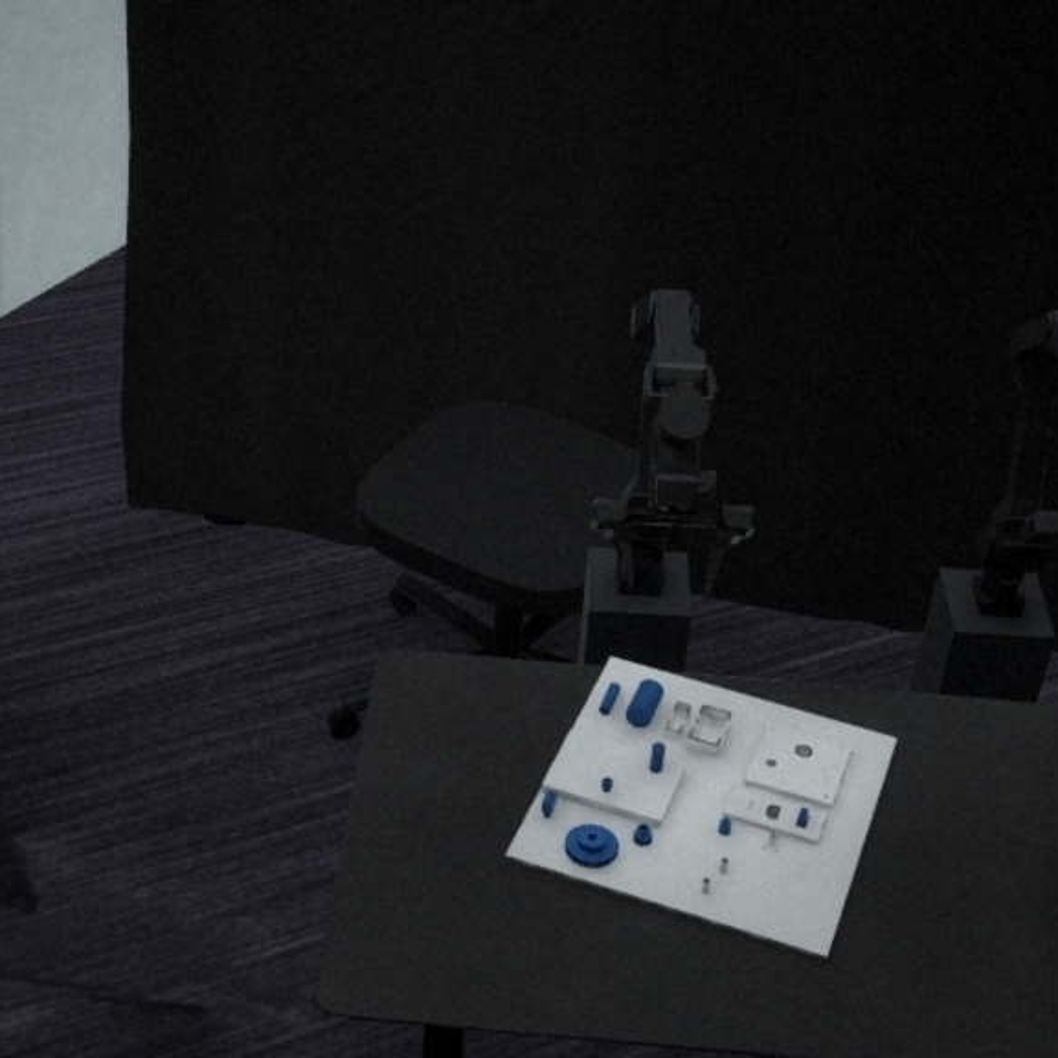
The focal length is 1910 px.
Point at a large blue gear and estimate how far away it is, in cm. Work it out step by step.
Location: (577, 845)
Edges: (564, 845), (619, 845)
Span in the image = 619 - 564 = 55 px
Physical span ~ 6.4 cm
Distance = focal length * physical span / span in the image = 1910 * 6.4 / 55 = 222.3 cm
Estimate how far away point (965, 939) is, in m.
2.162
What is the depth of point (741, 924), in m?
2.147
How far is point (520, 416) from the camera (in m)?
3.424
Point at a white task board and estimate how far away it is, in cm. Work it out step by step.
Location: (704, 765)
Edges: (558, 753), (861, 849)
Span in the image = sqrt((861 - 558)**2 + (849 - 753)**2) = 318 px
Physical span ~ 38.0 cm
Distance = focal length * physical span / span in the image = 1910 * 38.0 / 318 = 228.2 cm
